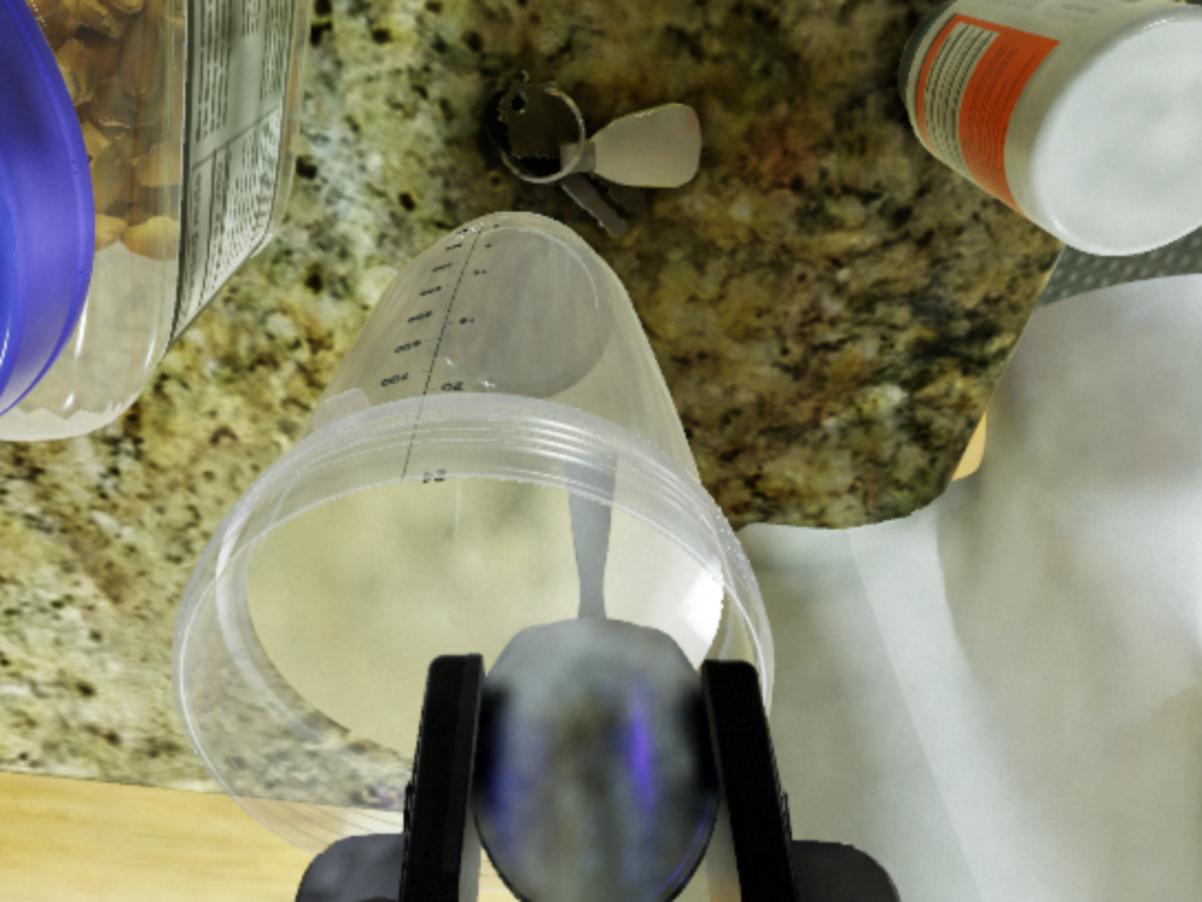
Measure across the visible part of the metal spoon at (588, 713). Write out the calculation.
Real span ≈ 3.1 cm
Edges: (481, 702), (709, 727)
Apparent span = √((709 − 481)² + (727 − 702)²) = 229 px
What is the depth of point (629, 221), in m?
0.301
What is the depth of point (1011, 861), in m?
0.249
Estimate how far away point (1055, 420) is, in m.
0.328
